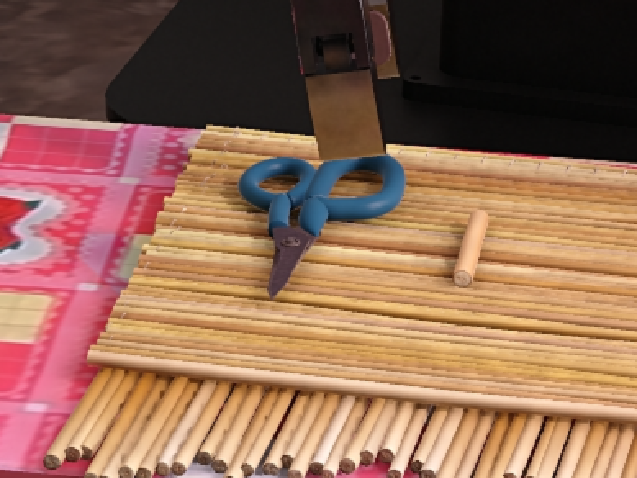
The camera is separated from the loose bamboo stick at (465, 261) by 2.45m.
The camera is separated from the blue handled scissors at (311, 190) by 2.53m.
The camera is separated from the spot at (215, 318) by 2.40m.
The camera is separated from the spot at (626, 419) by 2.31m.
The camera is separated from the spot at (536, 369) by 2.36m.
